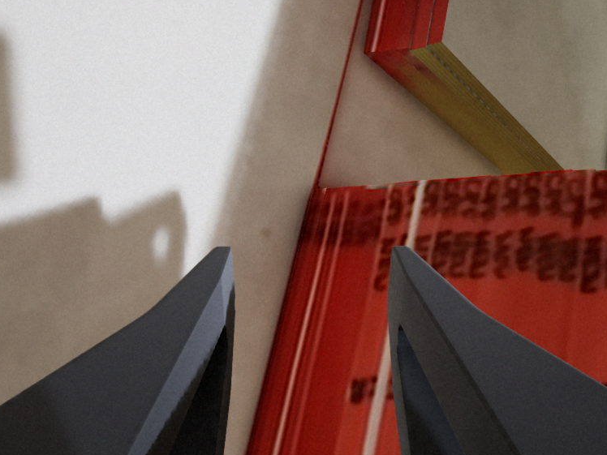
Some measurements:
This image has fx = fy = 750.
Query: For this image, determine the depth of pixel (8, 431).
Result: The camera is 2.7 inches from pixel (8, 431).
Query: the depth at pixel (399, 57)?
Result: It's 13.7 inches away.
Query: Quick one: pixel (579, 199) or pixel (392, 326), which is farther out from the camera?
Result: Pixel (579, 199) is the farther one.
Query: Please tell me the depth of pixel (126, 397) as seen from the camera.
Result: Approximately 3.0 inches.
Query: I want to know how far pixel (514, 220) is from the camera.
Result: I'd estimate 10.1 inches.
Query: Find the real distance, not the image one, between pixel (399, 57) and pixel (126, 397).
Result: Best guess: 11.6 inches.
Query: What's the camera depth reading for pixel (135, 366)?
Result: It's roughly 3.3 inches from the lens.
